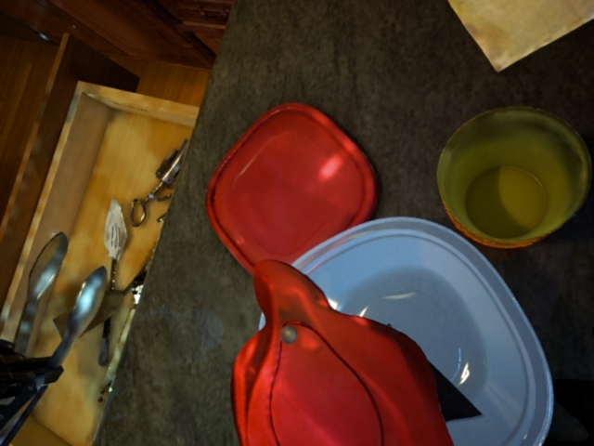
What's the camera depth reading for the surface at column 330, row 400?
277 millimetres
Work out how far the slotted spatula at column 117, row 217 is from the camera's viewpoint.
686 millimetres
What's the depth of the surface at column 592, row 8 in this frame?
333 millimetres
